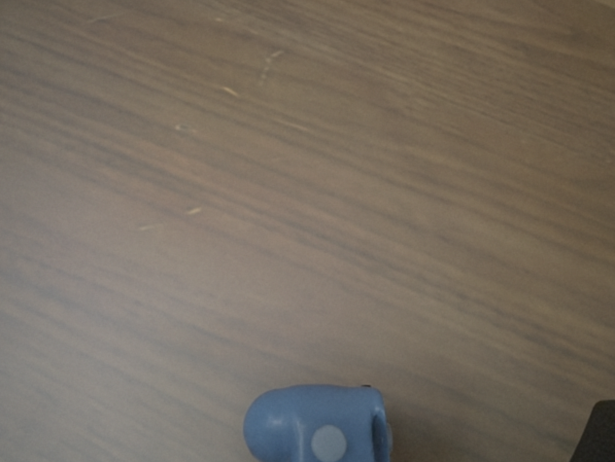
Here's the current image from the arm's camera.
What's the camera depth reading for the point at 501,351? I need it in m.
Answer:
About 0.200 meters
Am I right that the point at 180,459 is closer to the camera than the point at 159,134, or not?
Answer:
Yep
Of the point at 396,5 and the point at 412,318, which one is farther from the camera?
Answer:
The point at 396,5
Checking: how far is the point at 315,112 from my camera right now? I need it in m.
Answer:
About 0.232 meters
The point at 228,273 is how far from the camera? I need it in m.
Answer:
About 0.207 meters
